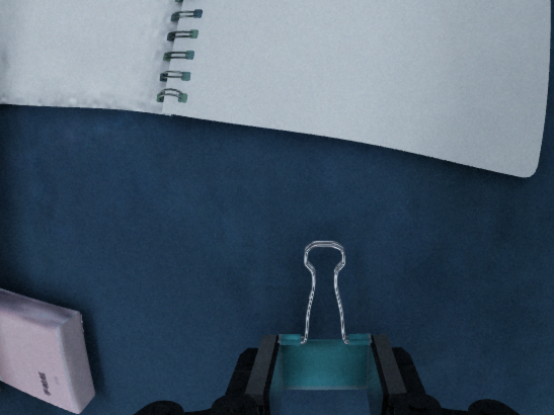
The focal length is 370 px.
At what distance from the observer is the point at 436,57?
0.407 feet

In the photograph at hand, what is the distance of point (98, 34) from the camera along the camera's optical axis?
139 millimetres

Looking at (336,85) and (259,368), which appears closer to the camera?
(259,368)

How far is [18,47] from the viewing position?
14.4 centimetres

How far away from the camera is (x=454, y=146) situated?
5.08 inches

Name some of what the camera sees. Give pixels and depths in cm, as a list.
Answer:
- pink tissue pack (42, 346): 14.9 cm
- teal binder clip (340, 374): 12.0 cm

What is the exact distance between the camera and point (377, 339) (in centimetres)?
11.8

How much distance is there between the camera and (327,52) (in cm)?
12.7

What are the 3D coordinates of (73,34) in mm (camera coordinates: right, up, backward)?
(-94, 77, -140)

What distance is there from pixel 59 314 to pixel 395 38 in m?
0.19

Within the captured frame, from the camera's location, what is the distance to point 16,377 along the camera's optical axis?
0.514 feet

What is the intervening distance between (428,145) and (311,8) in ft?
0.22

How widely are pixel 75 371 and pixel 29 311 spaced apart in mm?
37

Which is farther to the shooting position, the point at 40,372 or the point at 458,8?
the point at 40,372

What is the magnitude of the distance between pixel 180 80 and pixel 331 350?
11.2 centimetres

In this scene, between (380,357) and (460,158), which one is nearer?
(380,357)

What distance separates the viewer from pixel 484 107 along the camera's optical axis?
12.5 cm

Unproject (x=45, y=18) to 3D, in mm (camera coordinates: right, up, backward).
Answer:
(-114, 89, -140)
